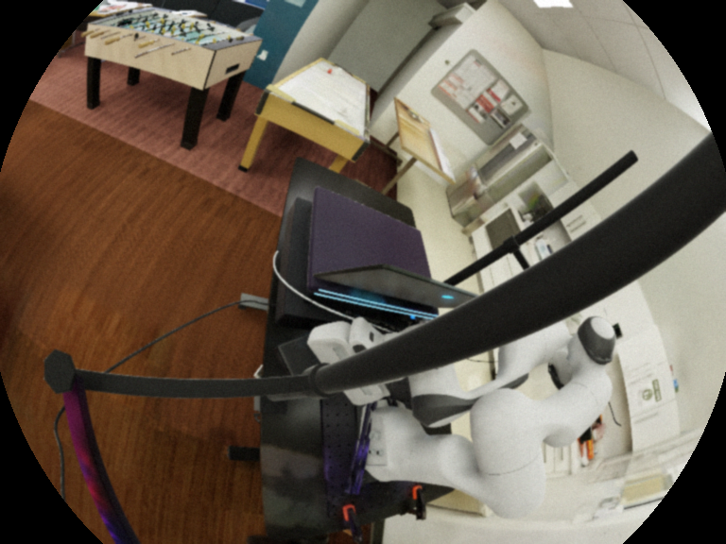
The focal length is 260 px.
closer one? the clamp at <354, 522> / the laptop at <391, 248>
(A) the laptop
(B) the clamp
(B)
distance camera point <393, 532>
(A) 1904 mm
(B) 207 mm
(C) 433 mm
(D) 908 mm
(D)
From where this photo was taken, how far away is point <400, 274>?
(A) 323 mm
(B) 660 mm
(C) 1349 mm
(A)
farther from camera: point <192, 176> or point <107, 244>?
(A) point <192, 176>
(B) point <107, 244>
(A)
